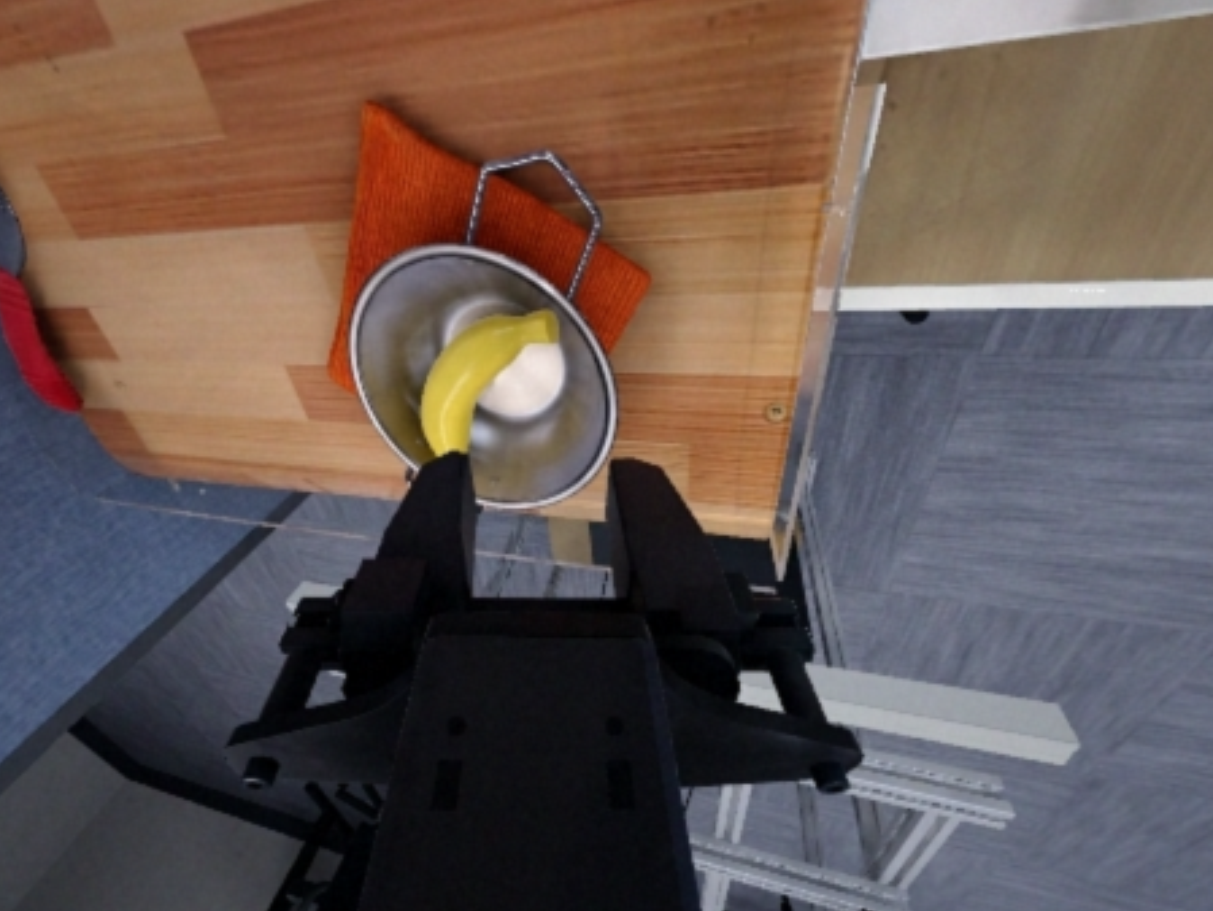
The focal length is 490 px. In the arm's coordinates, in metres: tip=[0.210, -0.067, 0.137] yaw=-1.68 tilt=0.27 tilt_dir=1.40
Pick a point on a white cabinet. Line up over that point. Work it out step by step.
White cabinet: at (1190, 290)
Spot straight below the gripper: (589, 386)
Error right in the picture ≈ 0.248 m
Error up in the picture ≈ 0.015 m
Picture right, in the arm's axes = (cos(yaw), sin(yaw)) = (cos(-1.68), sin(-1.68)) = (-0.109, -0.994)
Picture up, in the arm's axes = (-sin(yaw), cos(yaw)) = (0.994, -0.109)
Move = error right × picture right + error up × picture up = 0.248 × (-0.109, -0.994) + 0.015 × (0.994, -0.109) = (-0.012, -0.248) m
Goal = tip + move = (0.210, -0.067) + (-0.012, -0.248) = (0.198, -0.315) m
Length of the move = √((-0.012)² + (-0.248)²) = 0.248 m
Lined up already (within 0.02 m)? 0.248 ≥ 0.02, so no
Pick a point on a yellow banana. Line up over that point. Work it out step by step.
Yellow banana: at (474, 366)
Spot straight below the gripper: (589, 386)
Error right in the picture ≈ -0.038 m
Error up in the picture ≈ 0.011 m
Picture right, in the arm's axes = (cos(yaw), sin(yaw)) = (cos(-1.68), sin(-1.68)) = (-0.109, -0.994)
Picture up, in the arm's axes = (-sin(yaw), cos(yaw)) = (0.994, -0.109)
Move = error right × picture right + error up × picture up = -0.038 × (-0.109, -0.994) + 0.011 × (0.994, -0.109) = (0.015, 0.037) m
Goal = tip + move = (0.210, -0.067) + (0.015, 0.037) = (0.225, -0.030) m
Length of the move = √(0.015² + 0.037²) = 0.040 m
Lined up already (within 0.02 m)? 0.040 ≥ 0.02, so no
